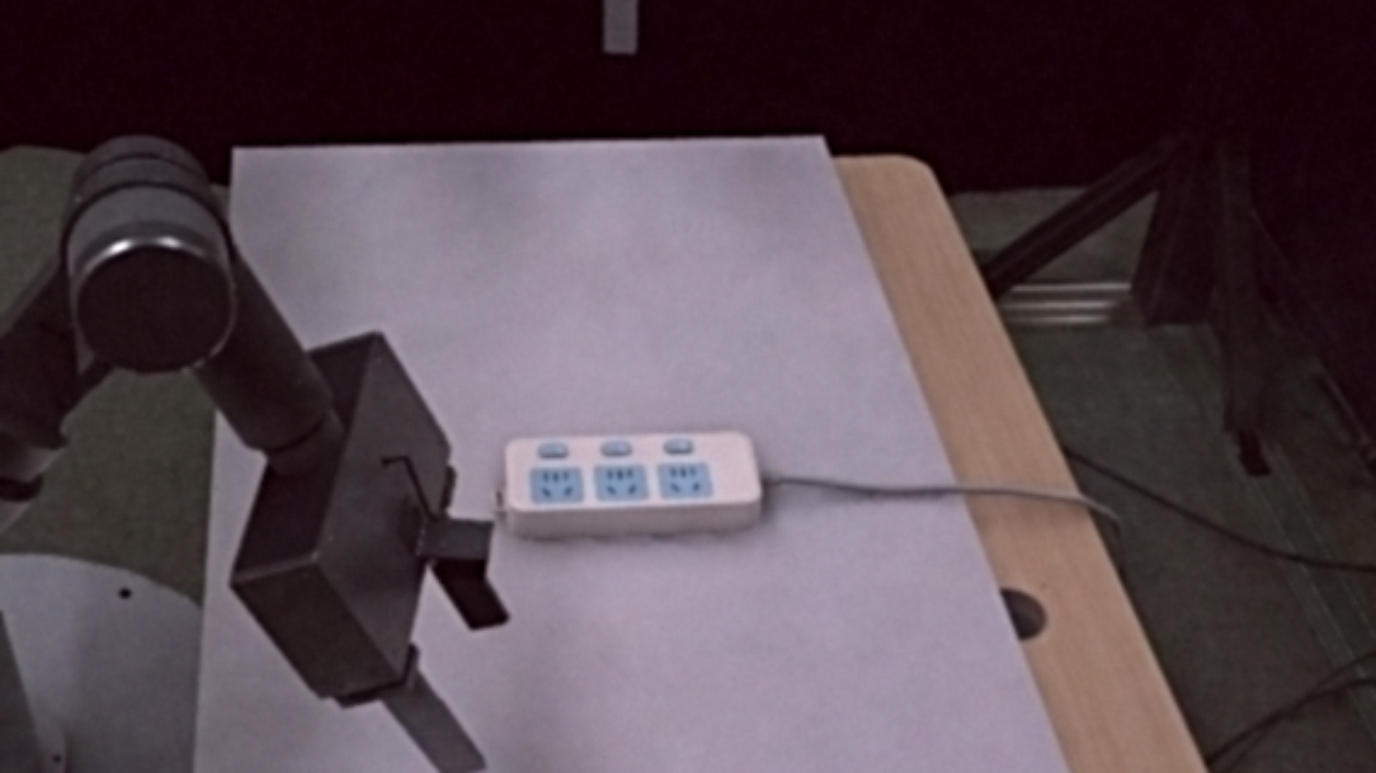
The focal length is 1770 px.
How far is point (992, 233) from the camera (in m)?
2.576
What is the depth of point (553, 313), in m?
1.317
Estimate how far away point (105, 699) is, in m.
1.454
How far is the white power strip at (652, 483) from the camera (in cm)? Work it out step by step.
Real size ≈ 19.1 cm
Edges: (494, 490), (784, 478)
Apparent size = sqrt((784 - 494)^2 + (490 - 478)^2) = 290 px
Depth = focal length * real size / apparent size = 1770 * 19.1 / 290 = 116.6 cm
